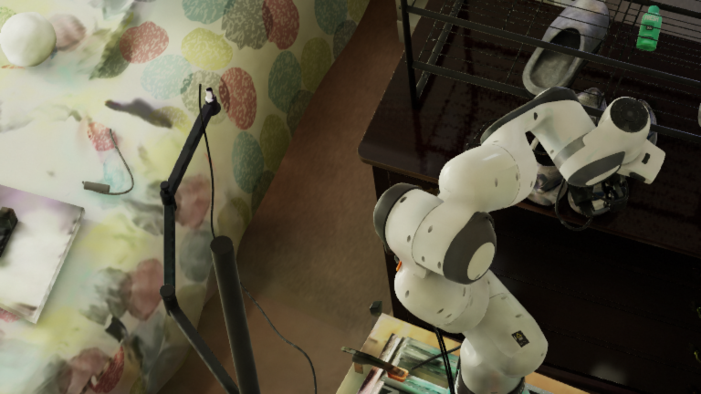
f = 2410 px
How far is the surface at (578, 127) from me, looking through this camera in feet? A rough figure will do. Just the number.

14

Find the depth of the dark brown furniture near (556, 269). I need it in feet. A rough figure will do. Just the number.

16

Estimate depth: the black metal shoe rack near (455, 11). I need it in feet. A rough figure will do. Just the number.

16

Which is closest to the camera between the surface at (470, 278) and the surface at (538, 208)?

surface at (470, 278)

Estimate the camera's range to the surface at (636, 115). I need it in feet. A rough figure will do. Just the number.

14

